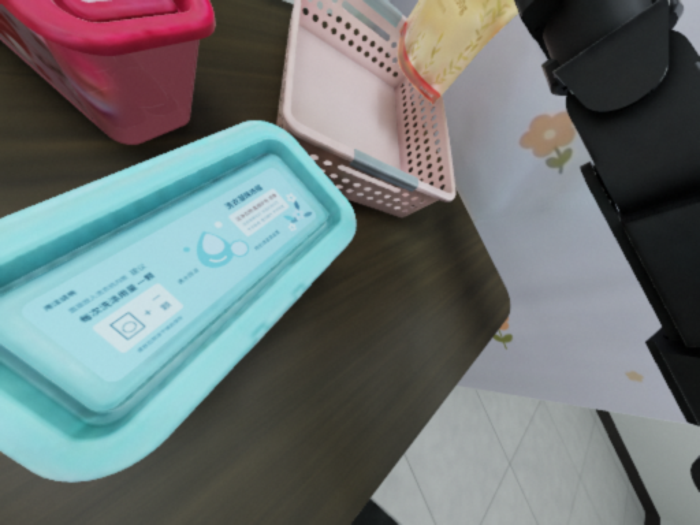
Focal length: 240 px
What's the spatial distance between pixel (111, 447) and the pink basket seen at (316, 86)? Use a full sentence.
The Euclidean distance from pixel (111, 447) to the pink basket seen at (316, 86) measures 0.400 m.

How far is the pink basket seen at (316, 86) from where the picture was taken? Use a full sentence.
Relative to the camera, the pink basket seen at (316, 86) sits at a depth of 0.337 m.

Could you check which is nearer to the camera, pixel (177, 516) or pixel (494, 32)? Use a full sentence.
Comparing how far pixel (177, 516) and pixel (494, 32) are from the camera, the nearer is pixel (177, 516).

How far away from the viewer does the turquoise plastic lidded box seen at (120, 248) sit? Use a full sentence.
The estimated depth of the turquoise plastic lidded box seen at (120, 248) from the camera is 0.108 m.

